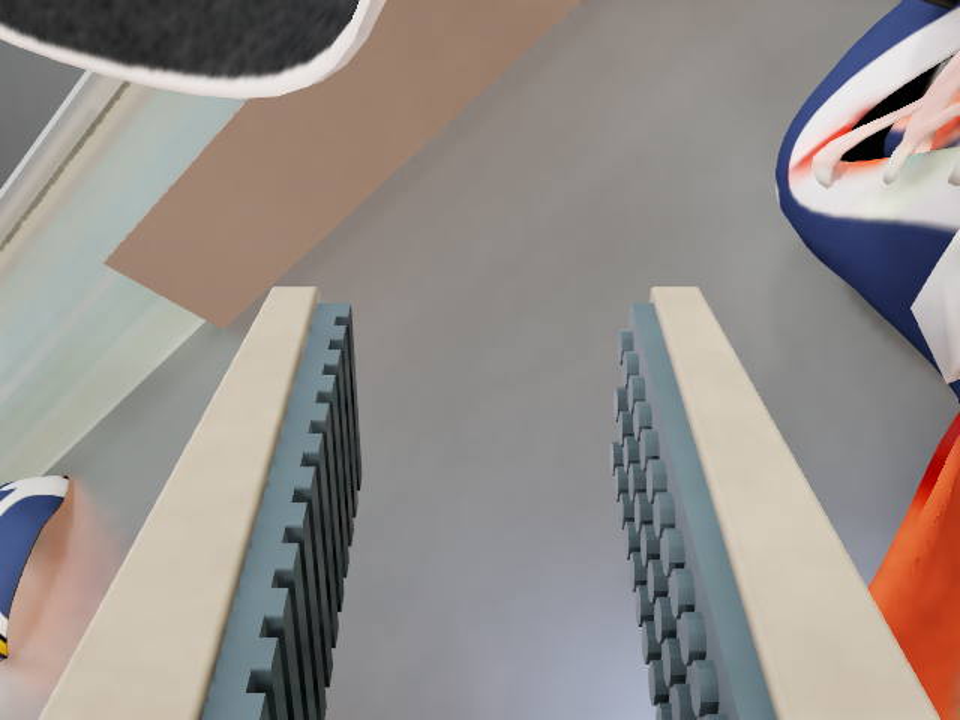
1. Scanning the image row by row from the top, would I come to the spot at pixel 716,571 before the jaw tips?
no
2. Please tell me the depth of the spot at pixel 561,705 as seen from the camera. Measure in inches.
15.8
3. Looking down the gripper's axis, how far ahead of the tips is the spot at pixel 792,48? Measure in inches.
15.8
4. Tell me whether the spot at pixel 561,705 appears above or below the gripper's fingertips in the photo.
below
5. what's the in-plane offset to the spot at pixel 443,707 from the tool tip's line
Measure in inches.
left: 0.6, then down: 11.6
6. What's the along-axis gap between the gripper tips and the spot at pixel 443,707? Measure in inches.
9.4
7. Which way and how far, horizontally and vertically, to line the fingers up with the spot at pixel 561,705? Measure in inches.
right: 1.1, then down: 9.9
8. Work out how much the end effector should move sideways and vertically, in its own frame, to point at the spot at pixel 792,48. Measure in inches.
right: 5.3, then down: 2.8
